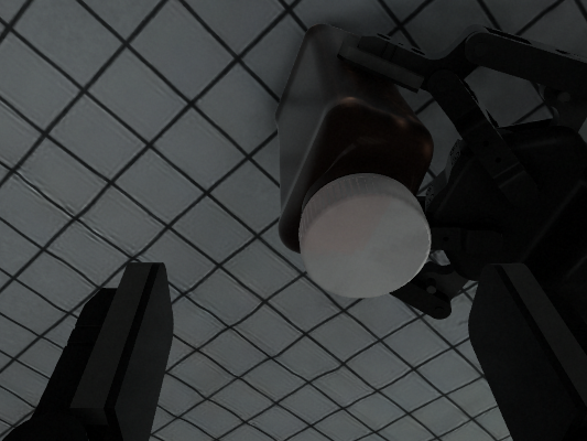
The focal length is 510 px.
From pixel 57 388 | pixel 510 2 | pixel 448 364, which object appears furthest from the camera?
pixel 448 364

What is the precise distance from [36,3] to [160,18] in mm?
64

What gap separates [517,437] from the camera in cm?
9.4

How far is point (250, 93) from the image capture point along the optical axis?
296mm

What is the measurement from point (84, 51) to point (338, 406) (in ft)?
1.16

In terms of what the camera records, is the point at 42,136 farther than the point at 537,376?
Yes

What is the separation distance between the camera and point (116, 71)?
284 mm

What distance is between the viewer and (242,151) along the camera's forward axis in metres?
0.32

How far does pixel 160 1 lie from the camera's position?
10.47 inches

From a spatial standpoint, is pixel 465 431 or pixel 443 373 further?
pixel 465 431

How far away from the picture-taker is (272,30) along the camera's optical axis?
27.7cm

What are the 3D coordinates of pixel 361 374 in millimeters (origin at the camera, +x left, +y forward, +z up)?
(-58, 435, -130)

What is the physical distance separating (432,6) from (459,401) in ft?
1.13

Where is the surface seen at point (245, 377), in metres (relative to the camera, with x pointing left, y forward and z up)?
(0.041, 0.434, -0.134)

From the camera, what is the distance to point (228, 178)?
0.33 metres

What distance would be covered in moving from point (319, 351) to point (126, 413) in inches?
13.81

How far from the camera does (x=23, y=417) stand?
44.9cm

